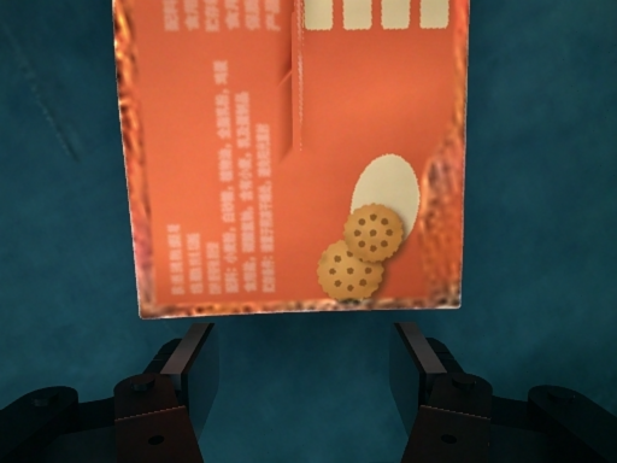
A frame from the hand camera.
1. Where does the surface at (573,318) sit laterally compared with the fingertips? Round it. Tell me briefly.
My estimate is 4in right.
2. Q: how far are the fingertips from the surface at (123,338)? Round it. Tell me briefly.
Something like 3in.
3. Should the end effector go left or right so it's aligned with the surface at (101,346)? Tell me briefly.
Left, I think.
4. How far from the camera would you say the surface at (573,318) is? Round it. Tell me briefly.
About 7in from the camera.
